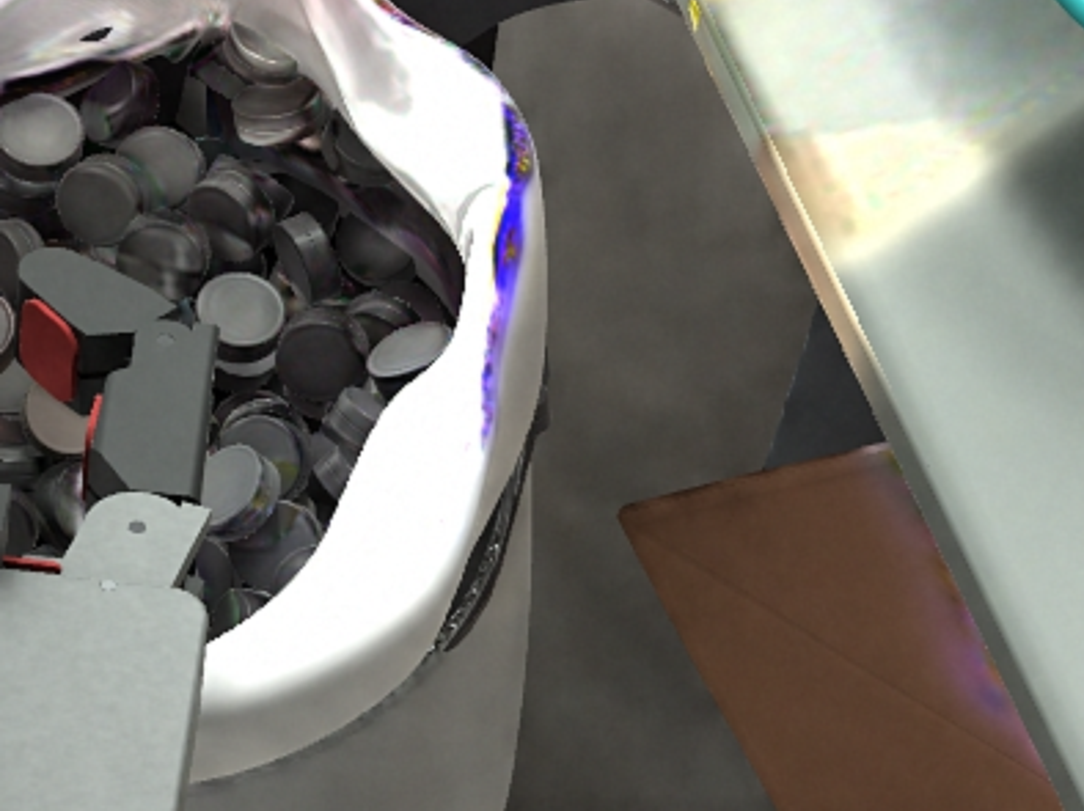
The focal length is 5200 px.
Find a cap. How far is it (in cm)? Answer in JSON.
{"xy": [26, 147], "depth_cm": 192.8}
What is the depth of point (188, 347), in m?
1.784
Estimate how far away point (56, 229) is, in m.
1.976
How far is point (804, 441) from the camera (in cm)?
237.9
